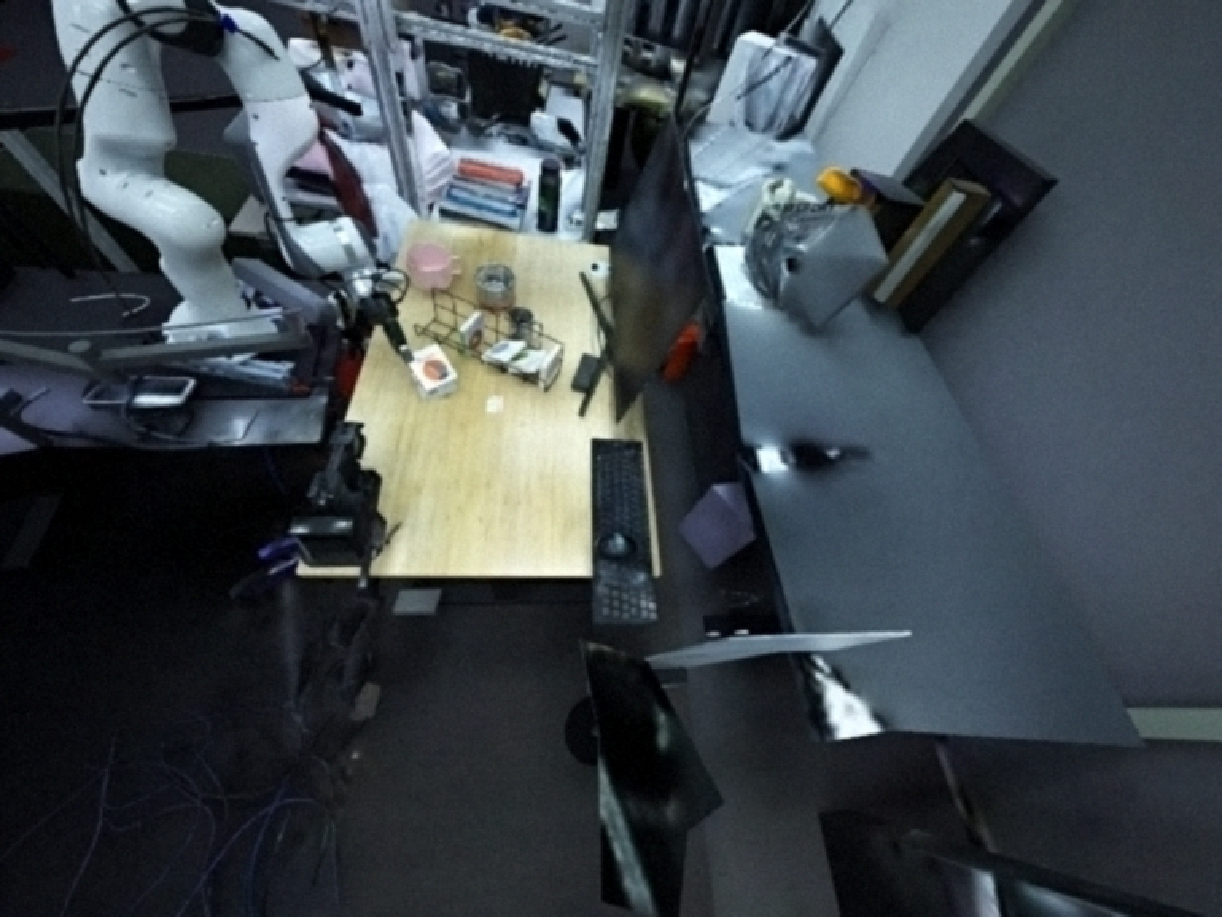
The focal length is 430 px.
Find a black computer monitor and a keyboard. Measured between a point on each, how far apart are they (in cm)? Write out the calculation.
Black computer monitor: at (662, 282), depth ~ 97.2 cm
Keyboard: at (629, 516), depth ~ 97.1 cm
Gap in the image plane ~ 53.6 cm
Depth gap = 97.2 - 97.1 = 0.1 cm
Total distance = sqrt(gap in the image plane**2 + depth gap**2) = sqrt(53.6**2 + 0.1**2) = 53.6 cm
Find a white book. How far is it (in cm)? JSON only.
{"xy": [438, 366], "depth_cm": 110.1}
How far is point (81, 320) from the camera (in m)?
1.09
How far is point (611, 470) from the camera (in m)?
1.02
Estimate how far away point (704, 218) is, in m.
1.88
